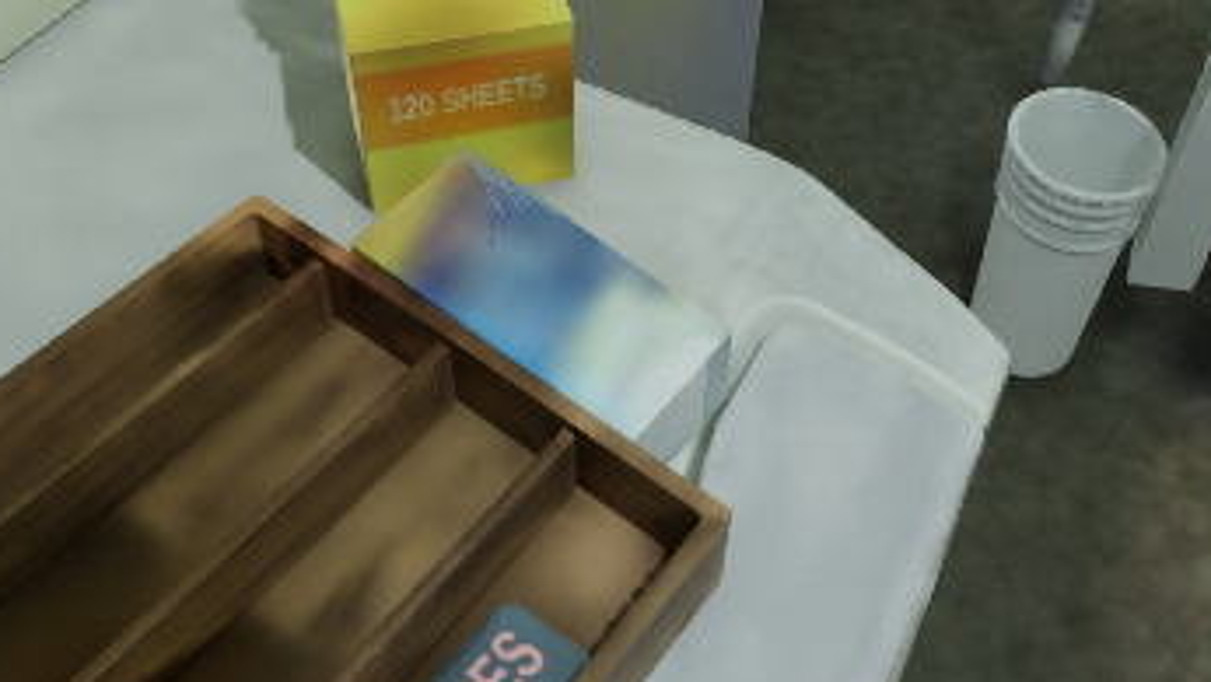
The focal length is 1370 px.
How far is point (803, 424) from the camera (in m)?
0.672
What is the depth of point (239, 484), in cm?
56.8
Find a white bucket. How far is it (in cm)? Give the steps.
Location: (1055, 141)
Endpoints: (994, 212), (1119, 253)
Size in the image = √((1119 - 994)² + (253 - 212)²) = 132 px
Physical size ≈ 16.1 cm
Distance = focal length · physical size / size in the image = 1370 · 16.1 / 132 = 167.1 cm
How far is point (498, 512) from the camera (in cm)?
52.5
